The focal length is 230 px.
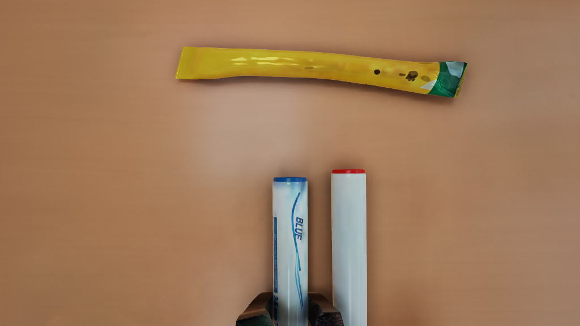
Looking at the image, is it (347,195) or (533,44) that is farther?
(533,44)

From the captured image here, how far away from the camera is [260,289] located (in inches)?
5.10

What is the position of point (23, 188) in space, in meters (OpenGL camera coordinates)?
(-0.156, -0.015, -0.133)

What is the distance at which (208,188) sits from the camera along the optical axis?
0.433ft

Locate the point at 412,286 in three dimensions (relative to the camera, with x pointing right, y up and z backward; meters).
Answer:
(0.069, -0.070, -0.129)

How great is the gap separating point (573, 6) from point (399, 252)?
17.9cm

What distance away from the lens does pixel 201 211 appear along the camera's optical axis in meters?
0.132

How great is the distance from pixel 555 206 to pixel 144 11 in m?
0.267

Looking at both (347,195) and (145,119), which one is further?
(145,119)

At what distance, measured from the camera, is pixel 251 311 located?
9.6 cm

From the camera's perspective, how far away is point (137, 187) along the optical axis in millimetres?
132

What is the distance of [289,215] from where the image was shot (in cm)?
10.9

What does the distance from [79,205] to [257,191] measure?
105mm

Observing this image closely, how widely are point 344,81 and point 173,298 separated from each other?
0.160m

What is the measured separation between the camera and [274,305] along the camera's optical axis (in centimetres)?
11.3

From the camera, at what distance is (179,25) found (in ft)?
0.447
